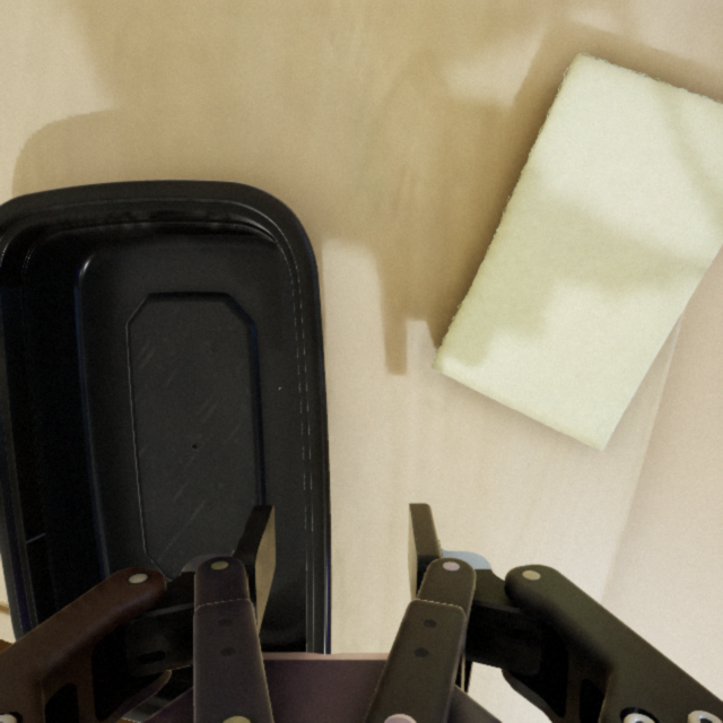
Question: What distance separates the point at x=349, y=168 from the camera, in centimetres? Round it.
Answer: 23 cm from the camera.

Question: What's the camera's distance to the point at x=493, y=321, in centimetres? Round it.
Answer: Somewhere near 20 cm.

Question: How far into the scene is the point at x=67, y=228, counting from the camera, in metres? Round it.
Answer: Roughly 0.24 m.

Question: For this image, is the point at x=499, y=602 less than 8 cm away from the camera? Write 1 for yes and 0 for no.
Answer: 0

